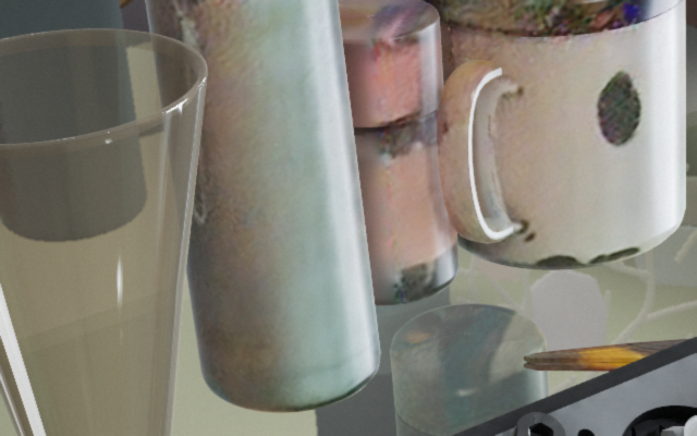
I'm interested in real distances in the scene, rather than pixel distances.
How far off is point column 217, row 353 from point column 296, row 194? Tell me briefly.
70mm
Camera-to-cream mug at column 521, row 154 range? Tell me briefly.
About 767mm from the camera.
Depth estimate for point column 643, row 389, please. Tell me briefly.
Depth: 274mm.
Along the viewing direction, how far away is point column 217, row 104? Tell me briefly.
About 658mm.
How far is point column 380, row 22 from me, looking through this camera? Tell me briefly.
747mm or so.
